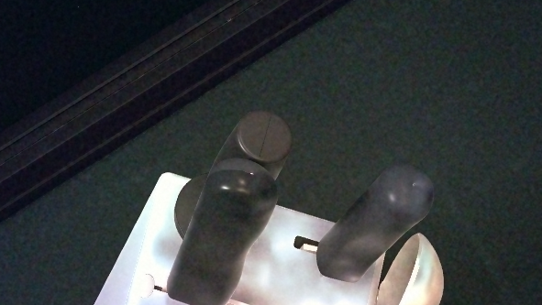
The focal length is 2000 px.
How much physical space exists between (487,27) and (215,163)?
0.216 meters

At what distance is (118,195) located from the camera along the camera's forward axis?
2.308 feet

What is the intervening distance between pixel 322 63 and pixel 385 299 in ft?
0.518

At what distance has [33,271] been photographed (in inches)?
27.47

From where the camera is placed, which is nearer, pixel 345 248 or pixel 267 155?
pixel 267 155

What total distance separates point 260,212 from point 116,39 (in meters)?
0.253

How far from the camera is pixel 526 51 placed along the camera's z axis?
0.684 meters

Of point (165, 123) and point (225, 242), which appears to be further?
point (165, 123)

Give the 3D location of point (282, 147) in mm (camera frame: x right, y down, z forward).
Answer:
(3, -1, 485)

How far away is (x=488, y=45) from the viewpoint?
2.264ft

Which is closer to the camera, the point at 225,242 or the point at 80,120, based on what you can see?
the point at 225,242

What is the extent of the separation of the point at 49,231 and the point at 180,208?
18.5 centimetres

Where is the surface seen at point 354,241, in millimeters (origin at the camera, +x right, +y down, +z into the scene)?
(21, 23, 511)

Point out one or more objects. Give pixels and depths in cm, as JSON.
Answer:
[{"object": "kitchen knife", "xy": [208, 286], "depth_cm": 50.5}]

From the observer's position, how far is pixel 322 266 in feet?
1.741

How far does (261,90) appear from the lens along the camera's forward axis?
0.708m

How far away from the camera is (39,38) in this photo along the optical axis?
691 mm

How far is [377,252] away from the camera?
1.695ft
